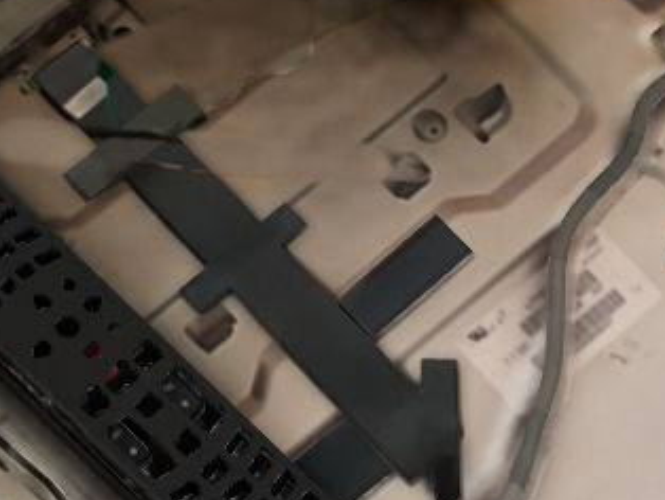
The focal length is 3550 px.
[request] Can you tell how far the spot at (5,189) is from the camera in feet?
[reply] approximately 4.7 feet
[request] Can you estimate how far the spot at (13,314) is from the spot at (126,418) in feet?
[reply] approximately 0.2 feet
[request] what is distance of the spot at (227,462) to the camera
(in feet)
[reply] approximately 4.6 feet
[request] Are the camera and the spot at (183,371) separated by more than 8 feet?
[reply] no
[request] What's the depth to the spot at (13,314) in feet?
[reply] approximately 4.7 feet
